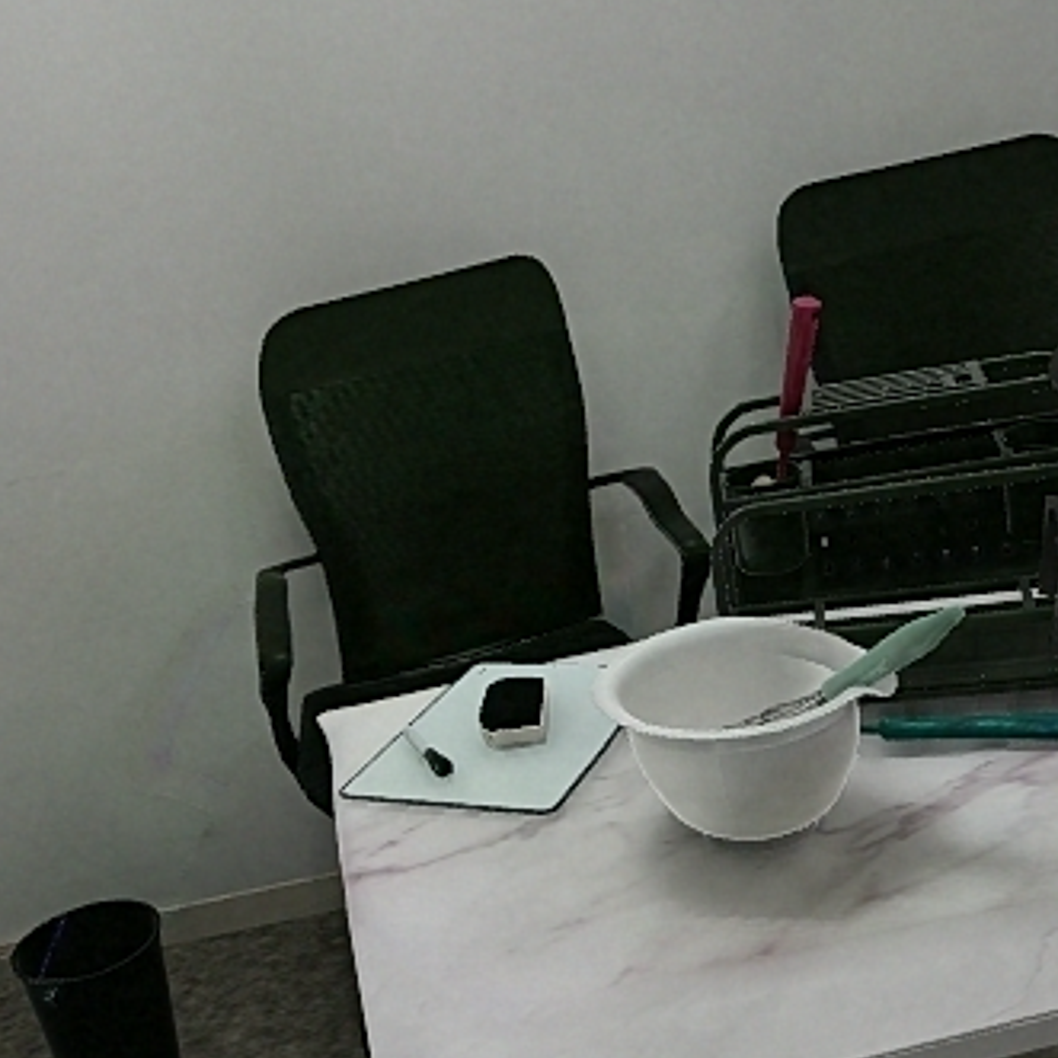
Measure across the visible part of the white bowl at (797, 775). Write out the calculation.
Real span ≈ 20.6 cm
Edges: (617, 656), (846, 777)
Span in the image = sqrt((846 - 617)^2 + (777 - 656)^2) = 259 px
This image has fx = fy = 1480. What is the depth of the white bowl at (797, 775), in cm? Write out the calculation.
Distance from the camera = focal length * real span / span in the image = 1480 * 20.6 / 259 = 117.7 cm
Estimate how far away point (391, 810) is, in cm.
134.1
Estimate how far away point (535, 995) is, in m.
1.028
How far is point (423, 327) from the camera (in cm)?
225.3
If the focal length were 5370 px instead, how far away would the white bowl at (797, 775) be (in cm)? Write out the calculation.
Distance from the camera = focal length * real span / span in the image = 5370 * 20.6 / 259 = 427.1 cm
